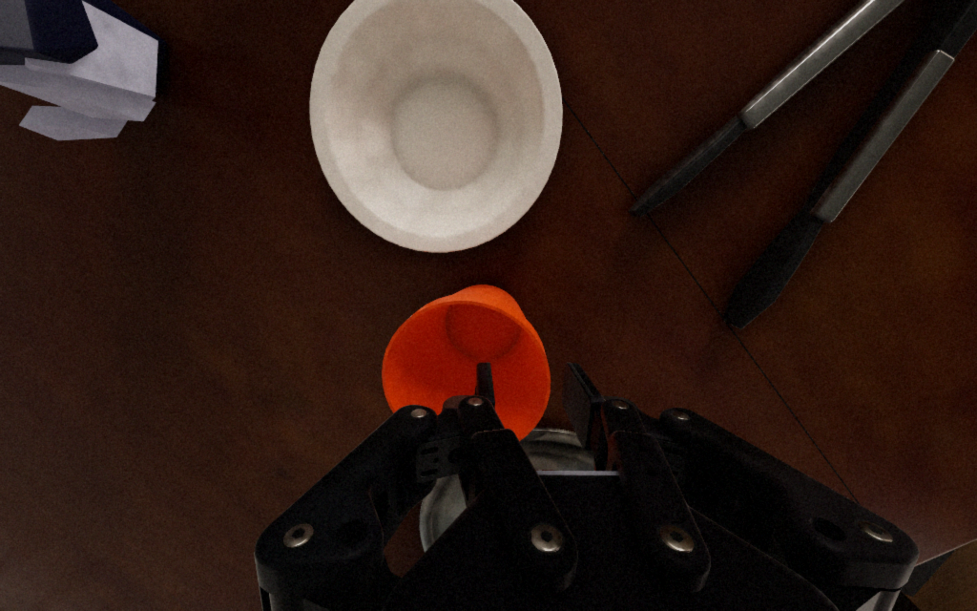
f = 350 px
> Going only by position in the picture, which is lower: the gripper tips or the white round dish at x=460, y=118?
the gripper tips
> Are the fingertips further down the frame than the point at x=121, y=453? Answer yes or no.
no
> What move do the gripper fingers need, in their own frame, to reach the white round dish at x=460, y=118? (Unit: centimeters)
3.1 cm to the left, 13.2 cm up, 8.3 cm forward
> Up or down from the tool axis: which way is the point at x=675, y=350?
down
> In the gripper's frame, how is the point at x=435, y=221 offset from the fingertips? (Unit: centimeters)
4.7 cm to the left, 7.2 cm up, 6.8 cm forward
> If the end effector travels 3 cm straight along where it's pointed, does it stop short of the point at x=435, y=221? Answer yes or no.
yes
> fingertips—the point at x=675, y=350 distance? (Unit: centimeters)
13.4 cm
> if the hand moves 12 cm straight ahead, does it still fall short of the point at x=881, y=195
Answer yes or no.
no
